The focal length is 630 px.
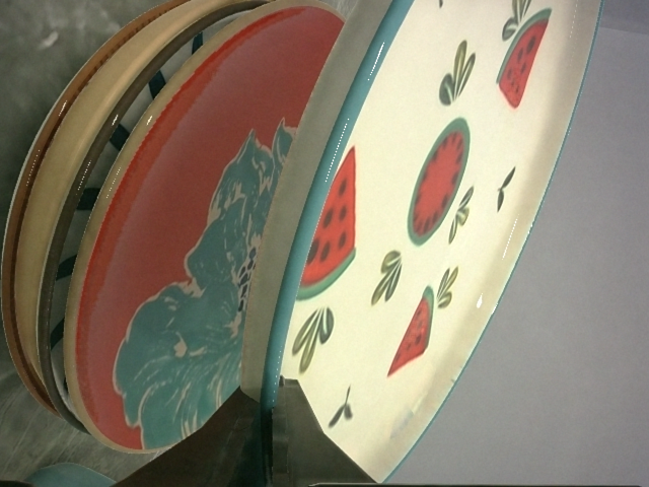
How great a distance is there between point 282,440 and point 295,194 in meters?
0.040

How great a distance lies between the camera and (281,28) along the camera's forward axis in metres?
0.251

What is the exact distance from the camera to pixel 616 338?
47.4 centimetres

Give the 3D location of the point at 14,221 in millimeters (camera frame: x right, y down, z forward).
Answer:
(-100, -7, 199)

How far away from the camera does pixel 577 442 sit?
1.449 feet

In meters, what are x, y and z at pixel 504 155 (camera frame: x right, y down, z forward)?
(0.072, -0.035, 0.256)

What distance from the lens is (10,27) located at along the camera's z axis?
218mm

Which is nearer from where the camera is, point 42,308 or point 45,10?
point 42,308

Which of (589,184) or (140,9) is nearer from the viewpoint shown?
(140,9)

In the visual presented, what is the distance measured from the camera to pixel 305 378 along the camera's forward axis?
6.57 inches

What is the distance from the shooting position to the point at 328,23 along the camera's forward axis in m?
0.274

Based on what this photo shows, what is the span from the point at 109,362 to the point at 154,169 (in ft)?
0.261

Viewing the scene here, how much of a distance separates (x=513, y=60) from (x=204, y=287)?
17.1 centimetres

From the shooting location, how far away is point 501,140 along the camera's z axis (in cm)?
24.5

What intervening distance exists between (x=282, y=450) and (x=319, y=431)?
1.0cm

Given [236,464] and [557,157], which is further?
[557,157]

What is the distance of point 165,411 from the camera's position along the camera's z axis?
297 millimetres
